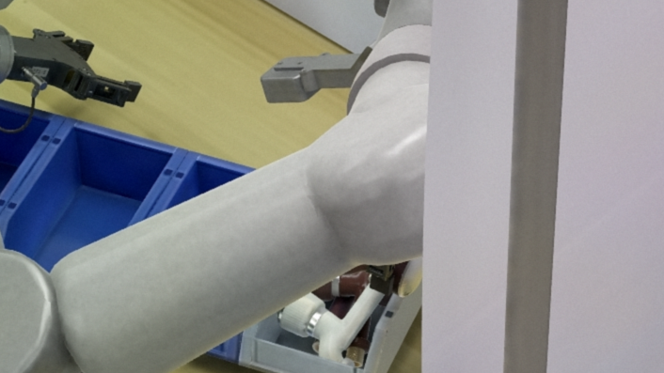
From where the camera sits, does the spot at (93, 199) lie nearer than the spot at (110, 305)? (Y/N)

N

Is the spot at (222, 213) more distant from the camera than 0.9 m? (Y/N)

Y

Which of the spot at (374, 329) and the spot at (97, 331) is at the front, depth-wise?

the spot at (97, 331)

